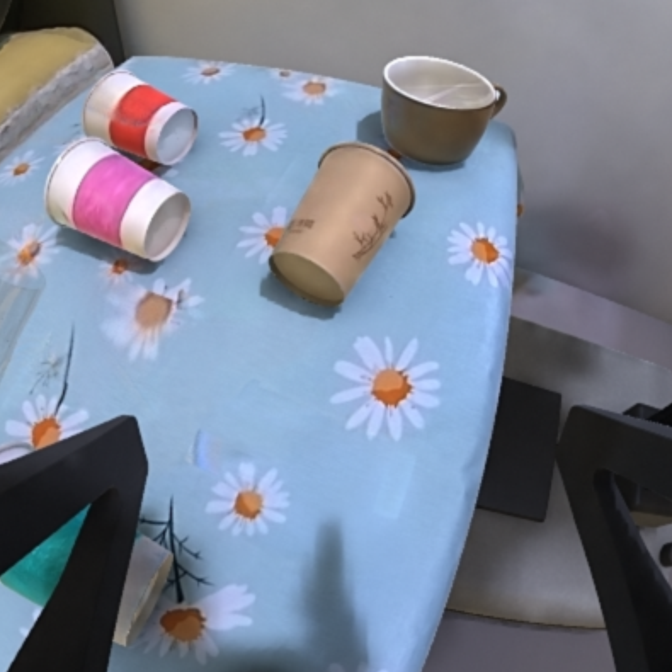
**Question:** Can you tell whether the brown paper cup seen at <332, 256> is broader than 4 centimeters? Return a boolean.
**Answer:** true

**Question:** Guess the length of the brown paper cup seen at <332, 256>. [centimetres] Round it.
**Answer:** 11 centimeters

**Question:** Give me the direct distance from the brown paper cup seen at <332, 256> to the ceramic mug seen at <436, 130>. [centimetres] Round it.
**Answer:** 17 centimeters

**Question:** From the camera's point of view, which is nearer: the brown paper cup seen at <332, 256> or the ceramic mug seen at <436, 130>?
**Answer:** the brown paper cup

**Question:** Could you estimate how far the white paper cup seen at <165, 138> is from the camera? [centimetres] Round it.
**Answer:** 34 centimeters

